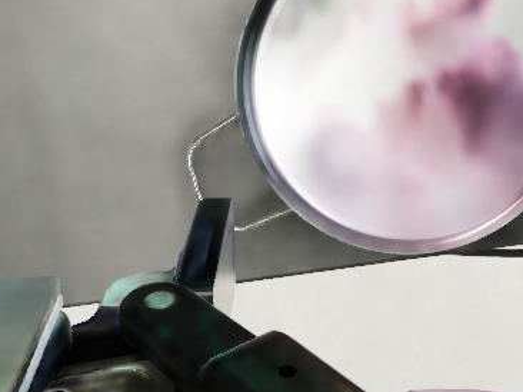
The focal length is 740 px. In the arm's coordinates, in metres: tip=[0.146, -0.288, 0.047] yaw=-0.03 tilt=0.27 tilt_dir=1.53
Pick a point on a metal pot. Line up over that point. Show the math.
Metal pot: at (447, 125)
Where the gripper would land: (418, 205)
Offset right in the picture ≈ 0.006 m
Offset up in the picture ≈ 0.019 m
Picture right, in the arm's axes = (cos(yaw), sin(yaw)) = (cos(-0.03), sin(-0.03)) = (1.000, -0.030)
Picture up, in the arm's axes = (-sin(yaw), cos(yaw)) = (0.030, 1.000)
Move = offset right × picture right + offset up × picture up = 0.006 × (1.000, -0.030) + 0.019 × (0.030, 1.000) = (0.007, 0.019) m
New position = tip + move = (0.146, -0.288) + (0.007, 0.019) = (0.153, -0.269) m
Length of the move = √(0.007² + 0.019²) = 0.02025 m
Lined up before moving (within 0.02 m)? 0.02025 ≥ 0.02, so no
